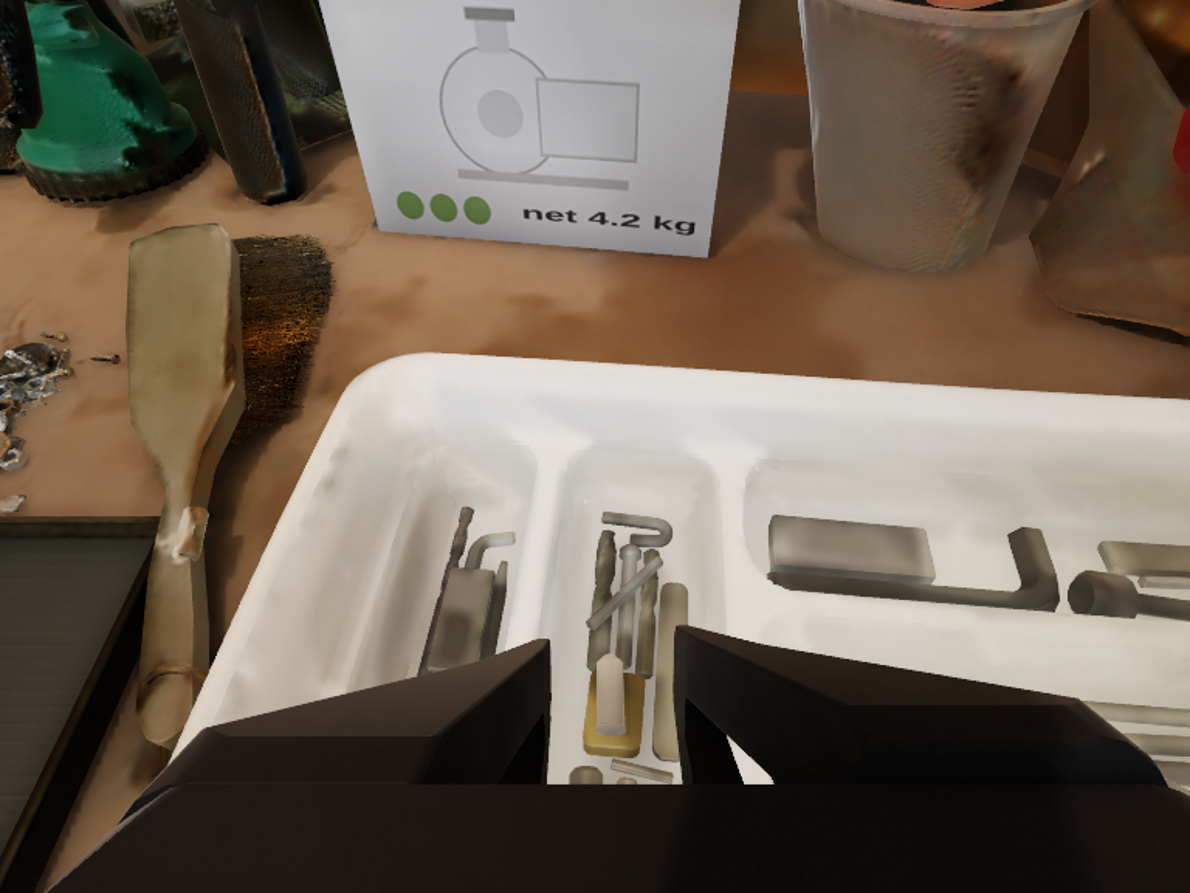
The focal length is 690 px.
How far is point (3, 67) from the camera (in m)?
0.35
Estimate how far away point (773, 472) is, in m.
0.27
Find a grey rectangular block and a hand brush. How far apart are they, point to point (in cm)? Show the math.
Grey rectangular block: at (459, 611), depth ≈ 24.9 cm
Hand brush: at (244, 363), depth ≈ 32.0 cm
Difference across the image ≈ 15.0 cm
Depth difference = 32.0 - 24.9 = 7.1 cm
Distance = √(difference across the image² + depth difference²) = √(15.0² + 7.1²) = 16.6 cm
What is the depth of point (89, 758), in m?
0.23
